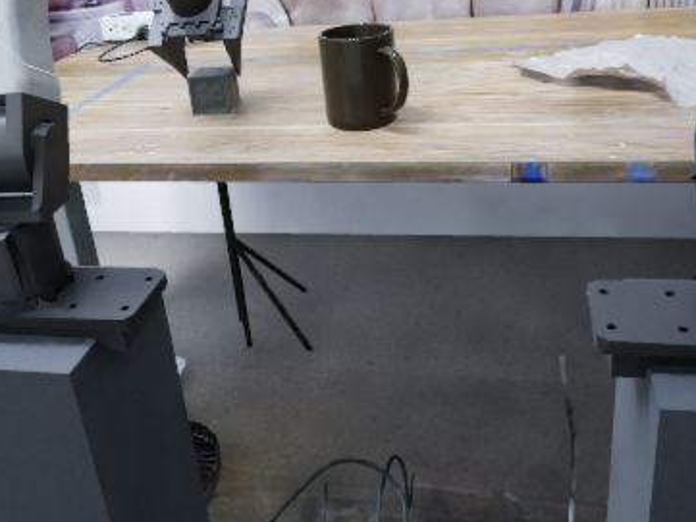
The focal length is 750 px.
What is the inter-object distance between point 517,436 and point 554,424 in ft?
0.286

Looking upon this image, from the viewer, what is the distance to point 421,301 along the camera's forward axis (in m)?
2.108

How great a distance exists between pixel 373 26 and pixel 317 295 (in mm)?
1359

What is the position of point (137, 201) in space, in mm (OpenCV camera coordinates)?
(-731, -210, 2599)

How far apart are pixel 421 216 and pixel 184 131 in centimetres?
156.7

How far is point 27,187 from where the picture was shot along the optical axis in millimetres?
516

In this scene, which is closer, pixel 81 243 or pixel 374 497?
pixel 81 243

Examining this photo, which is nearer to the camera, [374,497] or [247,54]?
[247,54]

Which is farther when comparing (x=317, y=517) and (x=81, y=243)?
(x=317, y=517)

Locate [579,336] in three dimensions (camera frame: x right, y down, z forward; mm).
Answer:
(573, 182, 1911)

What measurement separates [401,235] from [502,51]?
4.400ft

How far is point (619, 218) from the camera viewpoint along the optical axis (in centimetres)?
230.7

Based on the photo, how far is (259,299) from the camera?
218.7 cm

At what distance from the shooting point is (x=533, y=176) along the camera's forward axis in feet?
2.476

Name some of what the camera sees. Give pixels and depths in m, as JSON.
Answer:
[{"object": "grey cube", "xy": [207, 85], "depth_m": 0.958}, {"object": "crumpled sheet", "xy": [615, 58], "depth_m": 0.997}, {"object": "dark mug", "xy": [346, 62], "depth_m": 0.825}]

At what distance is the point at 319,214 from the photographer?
249.2 centimetres

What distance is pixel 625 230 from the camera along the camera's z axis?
2.322 meters

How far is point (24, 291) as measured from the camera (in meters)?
0.531
